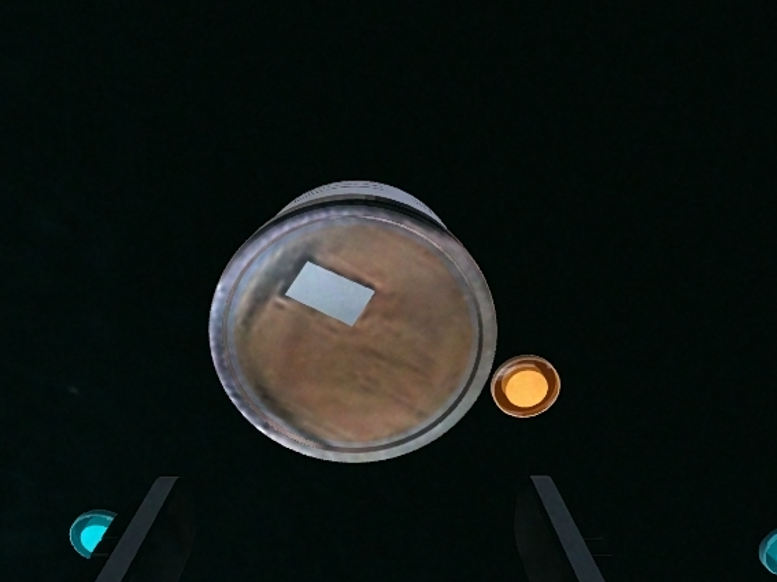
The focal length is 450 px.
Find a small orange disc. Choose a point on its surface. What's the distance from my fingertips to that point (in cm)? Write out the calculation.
Where the fingertips would meet: pixel (355, 485), depth ≈ 12.4 cm
Small orange disc: pixel (515, 380), depth ≈ 19.4 cm
Ahead = object depth − fingertip depth = 19.4 − 12.4 = 7.0 cm
Right of the fingertips ≈ 6.7 cm
Down from the fingertips ≈ -1.0 cm
Distance = √(ahead² + right² + down²) = √(7.0² + 6.7² + (-1.0)²) = 9.7 cm
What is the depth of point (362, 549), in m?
0.23
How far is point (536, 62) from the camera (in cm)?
16.6
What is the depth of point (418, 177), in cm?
17.7
